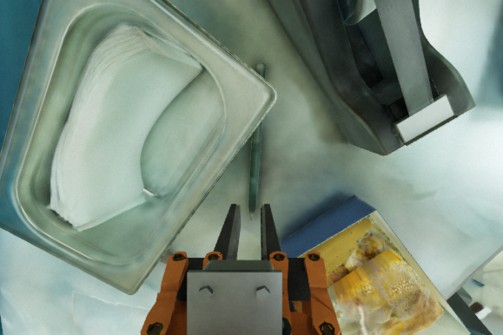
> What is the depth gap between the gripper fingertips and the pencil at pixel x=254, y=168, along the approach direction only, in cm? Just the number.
3.1
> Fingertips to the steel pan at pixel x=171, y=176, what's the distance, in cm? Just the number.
9.0
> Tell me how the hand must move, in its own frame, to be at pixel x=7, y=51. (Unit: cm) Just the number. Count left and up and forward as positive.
(+19.9, +12.5, +5.2)
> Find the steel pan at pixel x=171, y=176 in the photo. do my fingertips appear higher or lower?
lower
